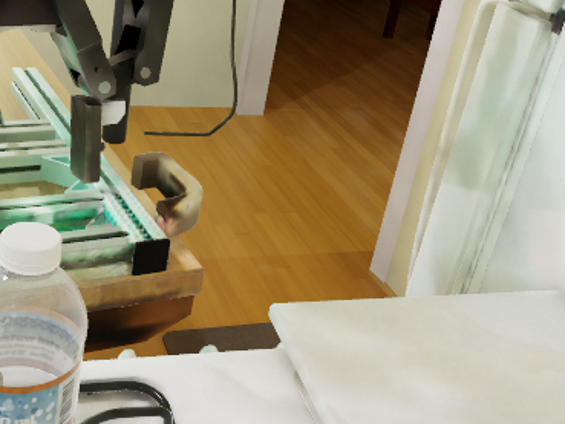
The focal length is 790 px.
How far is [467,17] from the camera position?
82.98 inches

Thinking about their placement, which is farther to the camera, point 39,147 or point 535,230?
point 39,147

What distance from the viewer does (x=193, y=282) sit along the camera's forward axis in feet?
2.76

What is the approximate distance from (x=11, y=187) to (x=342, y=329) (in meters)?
0.47

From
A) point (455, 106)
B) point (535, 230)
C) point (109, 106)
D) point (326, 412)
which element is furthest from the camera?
point (455, 106)

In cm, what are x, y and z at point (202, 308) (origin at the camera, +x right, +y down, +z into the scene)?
(-22.6, 27.1, 224.1)

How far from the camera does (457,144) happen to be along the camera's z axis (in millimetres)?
868

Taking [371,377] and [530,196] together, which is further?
[530,196]

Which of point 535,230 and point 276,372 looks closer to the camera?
point 276,372

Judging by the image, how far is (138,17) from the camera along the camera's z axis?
1.106 ft

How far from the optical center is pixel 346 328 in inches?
25.36

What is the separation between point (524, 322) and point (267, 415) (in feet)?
0.86

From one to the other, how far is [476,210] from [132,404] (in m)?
0.44

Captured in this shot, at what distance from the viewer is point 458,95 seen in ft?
2.93

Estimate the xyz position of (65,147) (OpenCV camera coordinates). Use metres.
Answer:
(-0.265, -0.078, 0.939)

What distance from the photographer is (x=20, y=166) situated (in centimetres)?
90.6

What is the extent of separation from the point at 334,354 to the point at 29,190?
467 millimetres

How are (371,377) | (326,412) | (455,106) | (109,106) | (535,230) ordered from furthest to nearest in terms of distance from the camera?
(455,106), (535,230), (371,377), (326,412), (109,106)

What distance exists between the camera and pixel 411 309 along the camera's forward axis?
0.69m

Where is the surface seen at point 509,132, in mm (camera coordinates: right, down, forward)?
(222, -79, 802)

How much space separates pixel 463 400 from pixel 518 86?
329 mm

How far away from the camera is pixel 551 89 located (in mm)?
752

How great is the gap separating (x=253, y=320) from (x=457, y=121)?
55.77 inches
